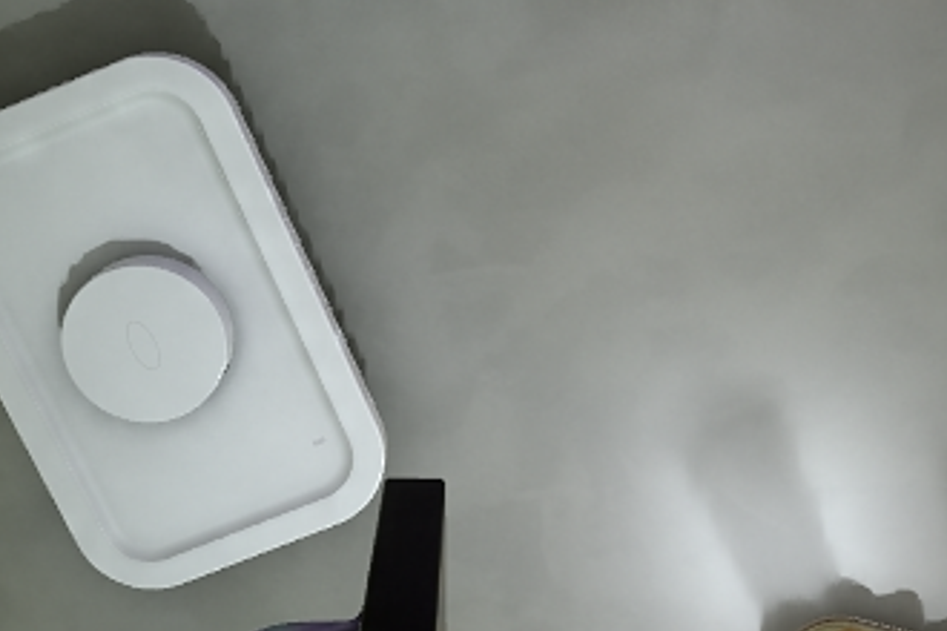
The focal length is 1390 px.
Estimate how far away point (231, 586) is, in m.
0.49
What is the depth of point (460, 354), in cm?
46.8
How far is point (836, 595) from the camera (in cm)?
49.3
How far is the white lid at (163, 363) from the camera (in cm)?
43.3
